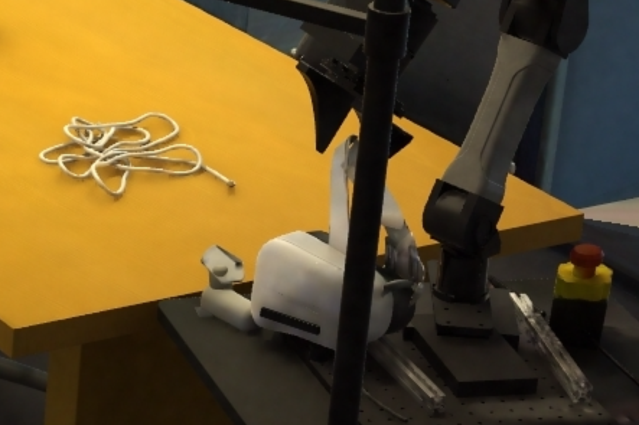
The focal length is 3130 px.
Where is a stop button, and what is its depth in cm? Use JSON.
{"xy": [582, 303], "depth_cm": 382.0}
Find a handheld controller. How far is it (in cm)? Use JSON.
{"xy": [218, 260], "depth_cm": 384.6}
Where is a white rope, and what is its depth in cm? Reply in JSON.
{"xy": [142, 154], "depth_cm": 429.2}
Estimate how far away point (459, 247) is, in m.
3.783
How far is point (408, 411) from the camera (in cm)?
361.5
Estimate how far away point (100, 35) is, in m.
4.804
